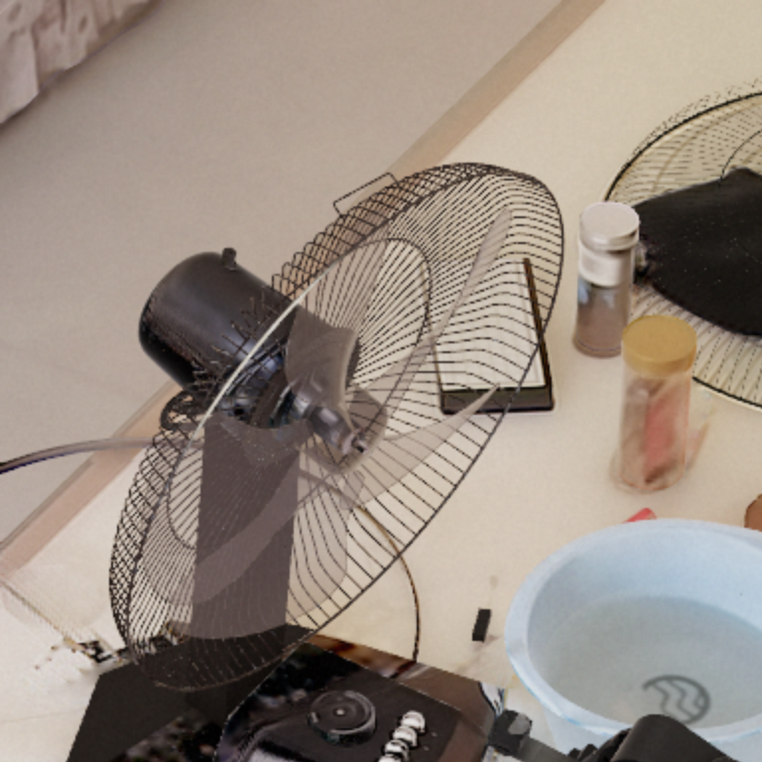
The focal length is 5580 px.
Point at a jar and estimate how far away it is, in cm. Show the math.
Location: (655, 403)
Edges: (619, 424), (688, 429)
Size in pixels = sqrt((688 - 619)**2 + (429 - 424)**2) = 69 px
Real size ~ 6.1 cm
Depth = focal length * real size / size in pixels = 5580 * 6.1 / 69 = 493.3 cm
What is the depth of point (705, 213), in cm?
524.8
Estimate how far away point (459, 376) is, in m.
5.034
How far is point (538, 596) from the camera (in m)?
4.704
